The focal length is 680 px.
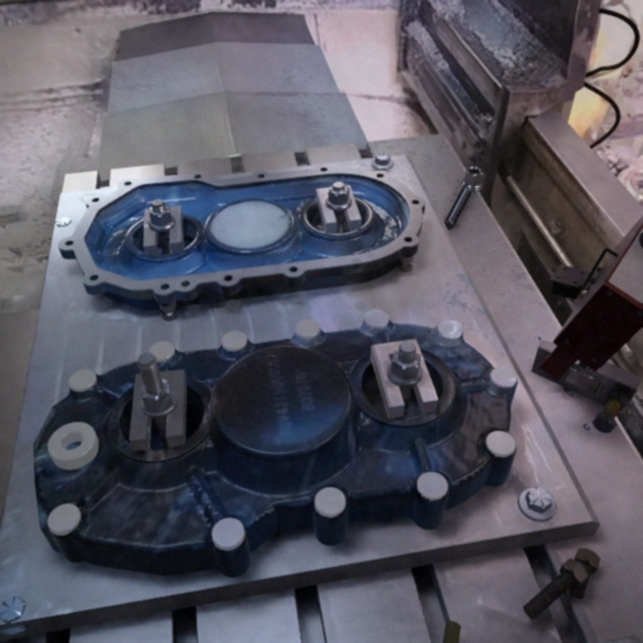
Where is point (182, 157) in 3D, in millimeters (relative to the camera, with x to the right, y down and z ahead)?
(-258, -305, 1265)

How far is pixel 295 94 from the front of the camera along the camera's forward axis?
1.454m

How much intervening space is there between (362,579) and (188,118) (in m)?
1.059

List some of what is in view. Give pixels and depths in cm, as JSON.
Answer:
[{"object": "threaded stud", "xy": [448, 221], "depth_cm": 90.1}, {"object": "steel clamp", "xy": [383, 350], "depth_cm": 61.6}]

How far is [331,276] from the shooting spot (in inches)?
30.76

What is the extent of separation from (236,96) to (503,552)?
112.0cm

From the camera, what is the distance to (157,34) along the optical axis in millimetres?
1737

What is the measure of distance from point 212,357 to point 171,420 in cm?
10.9

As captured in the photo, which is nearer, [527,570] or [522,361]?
[527,570]

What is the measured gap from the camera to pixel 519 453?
0.625m

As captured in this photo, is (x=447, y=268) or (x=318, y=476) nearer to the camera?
(x=318, y=476)

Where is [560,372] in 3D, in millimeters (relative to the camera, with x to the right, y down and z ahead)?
(236, 50, 676)

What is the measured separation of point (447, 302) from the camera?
77.1cm

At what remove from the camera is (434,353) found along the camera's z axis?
0.659 meters

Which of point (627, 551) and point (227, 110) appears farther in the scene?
point (227, 110)

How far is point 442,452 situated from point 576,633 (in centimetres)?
17.6

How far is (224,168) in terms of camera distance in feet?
3.386

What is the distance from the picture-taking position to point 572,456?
0.653m
